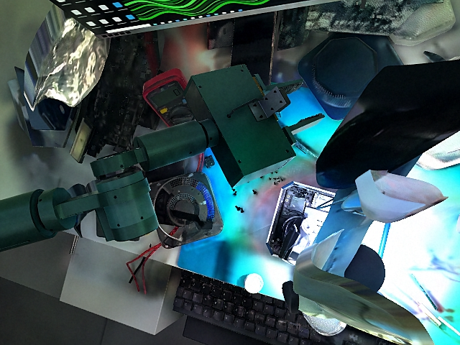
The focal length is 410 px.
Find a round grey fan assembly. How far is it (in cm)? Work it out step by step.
Pixel: (185, 214)
Endpoints: (175, 176), (194, 241)
Apparent span = sqrt((194 - 175)^2 + (241 - 176)^2) = 68 px
Physical span ≈ 11.8 cm
Depth = focal length * physical span / apparent span = 410 * 11.8 / 68 = 71.1 cm
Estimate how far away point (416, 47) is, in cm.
66.6
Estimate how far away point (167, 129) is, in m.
0.494
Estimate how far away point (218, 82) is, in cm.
54.4
